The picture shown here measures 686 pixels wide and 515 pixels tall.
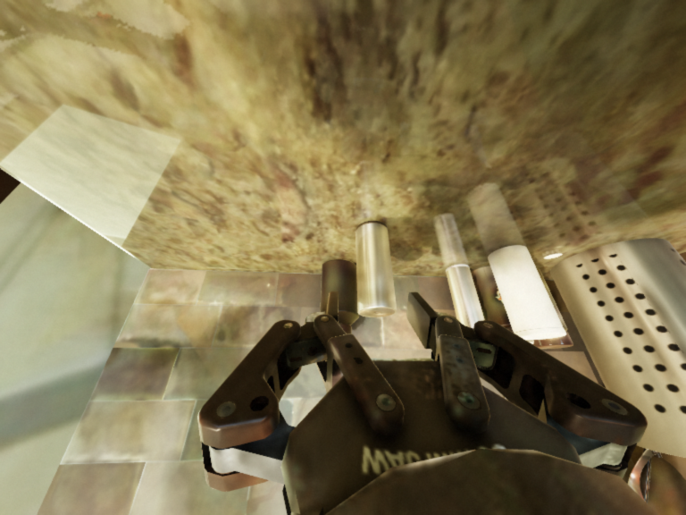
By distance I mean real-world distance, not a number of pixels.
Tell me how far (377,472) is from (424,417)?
23mm

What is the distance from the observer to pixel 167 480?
0.199 m

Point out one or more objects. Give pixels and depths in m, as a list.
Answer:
- curved shiny metallic band (635, 481): 0.199 m
- shiny silver cylinder (376, 274): 0.177 m
- white spice shaker (522, 277): 0.223 m

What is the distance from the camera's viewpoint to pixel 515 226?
8.34 inches

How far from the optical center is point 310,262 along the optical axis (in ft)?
0.905

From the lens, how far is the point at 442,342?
0.095 metres

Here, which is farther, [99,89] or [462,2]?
[99,89]

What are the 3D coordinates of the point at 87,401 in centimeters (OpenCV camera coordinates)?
(-26.3, 14.9, 23.1)

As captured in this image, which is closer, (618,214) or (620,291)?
(618,214)

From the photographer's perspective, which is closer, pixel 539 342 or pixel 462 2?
pixel 462 2

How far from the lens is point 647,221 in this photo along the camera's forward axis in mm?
205

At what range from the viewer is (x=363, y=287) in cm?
17.6

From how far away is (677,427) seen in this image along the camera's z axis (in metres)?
0.179

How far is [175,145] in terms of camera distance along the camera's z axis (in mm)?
139

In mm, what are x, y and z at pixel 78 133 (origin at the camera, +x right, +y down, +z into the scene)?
(-156, -73, 132)

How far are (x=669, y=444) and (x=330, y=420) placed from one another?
0.309m

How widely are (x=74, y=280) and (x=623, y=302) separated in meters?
0.621
